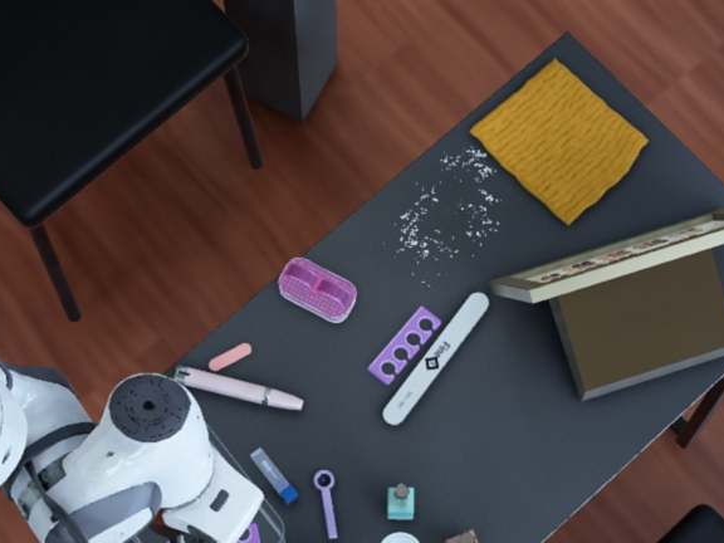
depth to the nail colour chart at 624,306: 2.03 metres
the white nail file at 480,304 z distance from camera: 2.10 metres
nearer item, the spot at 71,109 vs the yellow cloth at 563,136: The yellow cloth at 563,136
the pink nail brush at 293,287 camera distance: 2.09 metres
